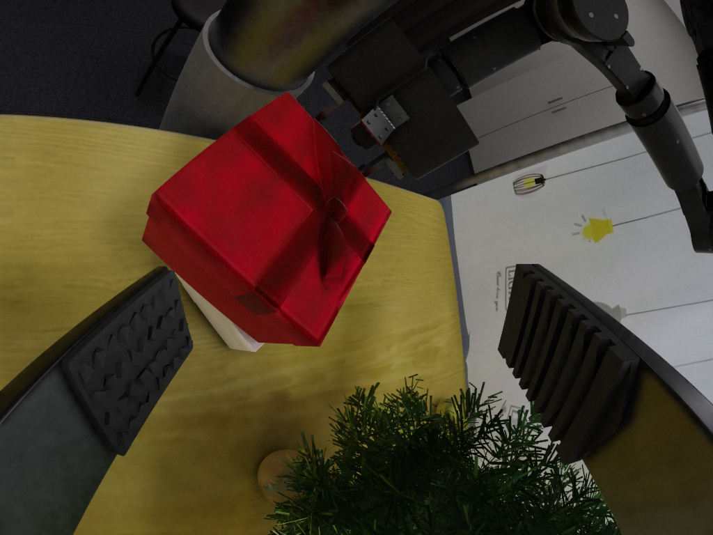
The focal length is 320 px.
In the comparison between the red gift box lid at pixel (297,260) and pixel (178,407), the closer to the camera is the red gift box lid at pixel (297,260).
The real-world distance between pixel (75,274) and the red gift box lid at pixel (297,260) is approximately 25.0 centimeters.
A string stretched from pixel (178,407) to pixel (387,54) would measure 41.0 centimeters.
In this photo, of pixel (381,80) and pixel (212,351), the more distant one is pixel (212,351).
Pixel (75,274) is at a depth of 24.1 centimeters.
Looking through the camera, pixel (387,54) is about 23.3 centimeters away.
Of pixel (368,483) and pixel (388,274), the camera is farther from pixel (388,274).
